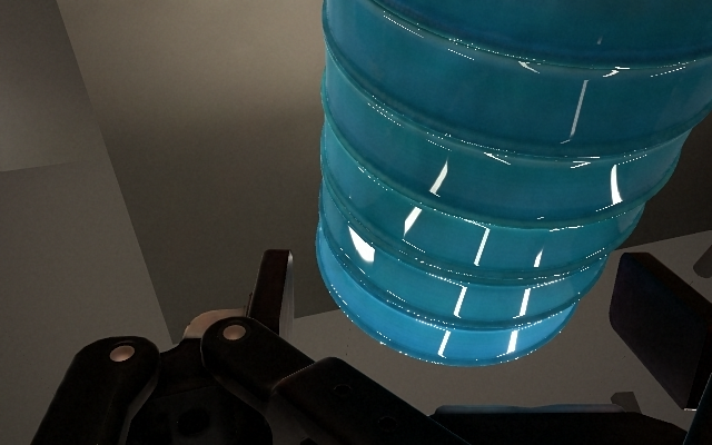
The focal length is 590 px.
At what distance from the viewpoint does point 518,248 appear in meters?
0.106

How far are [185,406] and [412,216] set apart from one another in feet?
0.170

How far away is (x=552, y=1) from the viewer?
70 millimetres

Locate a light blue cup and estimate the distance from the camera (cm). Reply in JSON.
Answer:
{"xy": [596, 194], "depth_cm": 9.6}

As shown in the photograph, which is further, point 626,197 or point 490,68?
point 626,197

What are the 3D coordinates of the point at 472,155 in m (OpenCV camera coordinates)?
(0.018, -0.010, 0.091)

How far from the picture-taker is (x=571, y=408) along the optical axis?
94 millimetres

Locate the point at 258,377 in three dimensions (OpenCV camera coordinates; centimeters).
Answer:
(-1.6, 2.5, 9.4)

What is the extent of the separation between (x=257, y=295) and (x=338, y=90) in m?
0.047

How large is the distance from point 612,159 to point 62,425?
89 mm

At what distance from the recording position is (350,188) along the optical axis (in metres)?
0.117

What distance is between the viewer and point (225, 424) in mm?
106

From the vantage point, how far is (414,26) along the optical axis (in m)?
0.080

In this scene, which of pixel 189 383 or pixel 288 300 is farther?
pixel 288 300

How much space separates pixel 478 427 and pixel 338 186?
5.6cm

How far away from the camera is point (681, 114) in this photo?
0.088 metres

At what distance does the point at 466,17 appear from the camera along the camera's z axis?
0.075m

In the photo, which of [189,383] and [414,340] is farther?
[414,340]
